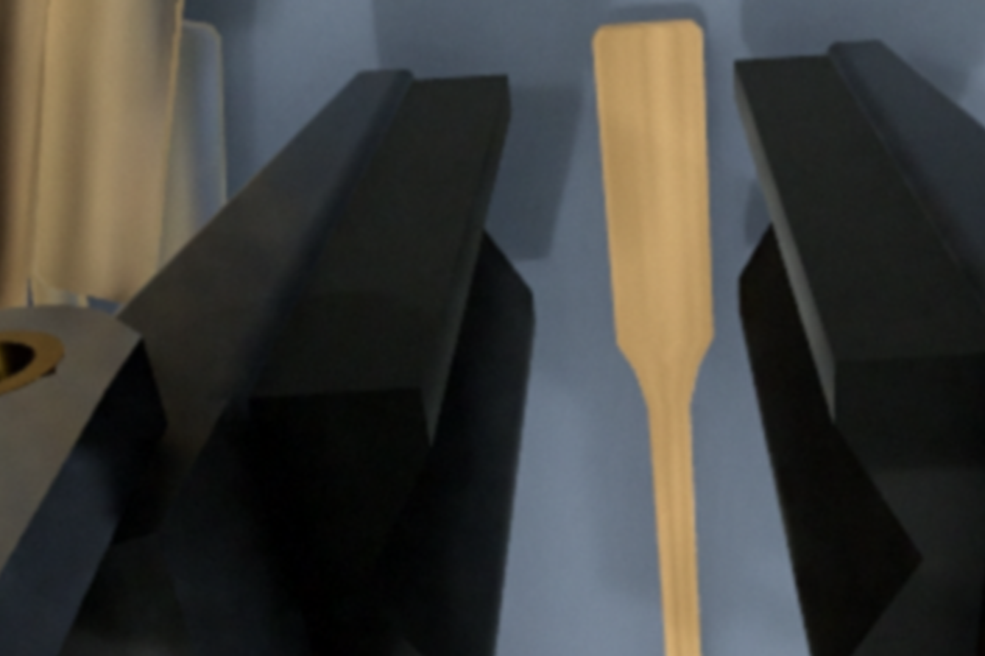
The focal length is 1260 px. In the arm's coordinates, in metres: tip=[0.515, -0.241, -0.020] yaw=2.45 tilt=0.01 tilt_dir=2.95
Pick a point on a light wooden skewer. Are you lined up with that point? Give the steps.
Light wooden skewer: pixel (665, 314)
Going straight down, the gripper lands at: (628, 182)
Error right in the picture ~ 0.003 m
Error up in the picture ~ -0.013 m
Picture right, in the arm's axes = (cos(yaw), sin(yaw)) = (cos(2.45), sin(2.45)) = (-0.770, 0.638)
Picture up, in the arm's axes = (-sin(yaw), cos(yaw)) = (-0.638, -0.770)
Move = error right * picture right + error up * picture up = 0.003 * (-0.770, 0.638) + (-0.013) * (-0.638, -0.770) = (0.006, 0.012) m
Goal = tip + move = (0.515, -0.241) + (0.006, 0.012) = (0.521, -0.229) m
Distance to move = sqrt(0.006**2 + 0.012**2) = 0.013 m
Lined up (within 0.02 m)? 0.013 < 0.02, so yes
